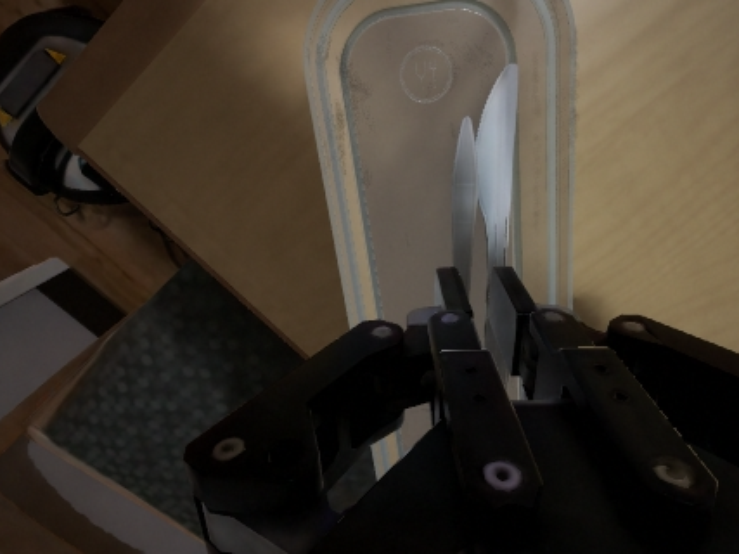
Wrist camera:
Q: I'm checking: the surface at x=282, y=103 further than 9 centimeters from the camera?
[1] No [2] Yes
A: [2]
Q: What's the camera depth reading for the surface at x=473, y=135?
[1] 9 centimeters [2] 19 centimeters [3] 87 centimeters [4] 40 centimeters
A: [2]
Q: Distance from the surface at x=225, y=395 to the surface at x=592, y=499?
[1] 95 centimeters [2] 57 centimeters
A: [2]
